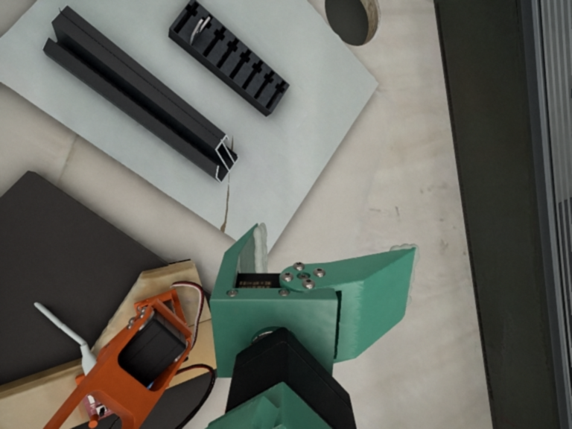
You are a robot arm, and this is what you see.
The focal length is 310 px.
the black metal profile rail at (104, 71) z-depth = 257 mm
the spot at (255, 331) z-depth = 120 mm
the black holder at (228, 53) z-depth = 304 mm
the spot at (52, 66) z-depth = 252 mm
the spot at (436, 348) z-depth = 481 mm
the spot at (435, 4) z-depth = 435 mm
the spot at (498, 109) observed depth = 399 mm
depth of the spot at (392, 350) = 443 mm
